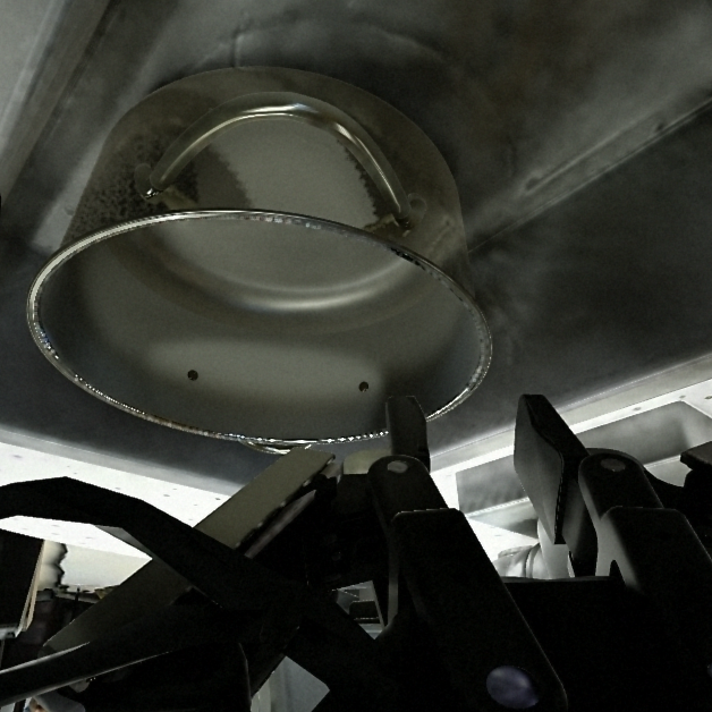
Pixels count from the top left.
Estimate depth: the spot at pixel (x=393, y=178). 129 mm
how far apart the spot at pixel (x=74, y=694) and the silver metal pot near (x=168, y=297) 180 mm
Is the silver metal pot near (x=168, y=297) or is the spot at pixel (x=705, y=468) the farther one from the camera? The silver metal pot near (x=168, y=297)
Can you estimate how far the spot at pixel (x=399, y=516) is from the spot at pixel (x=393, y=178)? 68 mm
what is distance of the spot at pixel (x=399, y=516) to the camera 101 mm
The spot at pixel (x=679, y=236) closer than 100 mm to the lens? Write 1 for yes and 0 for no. 0
